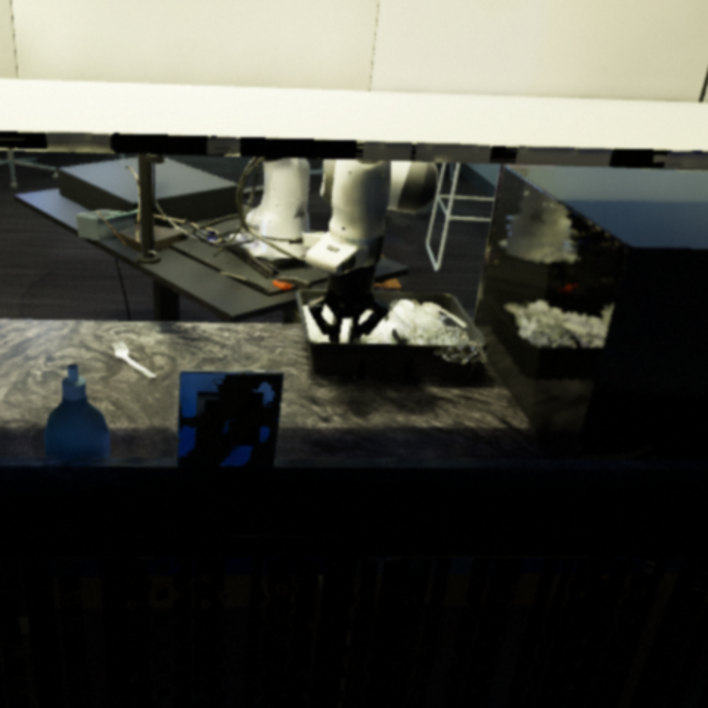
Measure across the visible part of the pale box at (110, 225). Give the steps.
Actual span ≈ 15.9 cm
Endpoints: (77, 225), (135, 225)
Apparent span = 135 - 77 = 58 px
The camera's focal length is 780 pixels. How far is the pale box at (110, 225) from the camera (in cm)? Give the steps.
Distance from the camera = focal length * actual span / apparent span = 780 * 15.9 / 58 = 213.8 cm
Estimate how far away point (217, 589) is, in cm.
98.5
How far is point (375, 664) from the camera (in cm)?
105.9
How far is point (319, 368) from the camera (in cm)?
131.8
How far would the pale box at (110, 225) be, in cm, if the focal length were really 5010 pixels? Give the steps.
Distance from the camera = focal length * actual span / apparent span = 5010 * 15.9 / 58 = 1373.4 cm
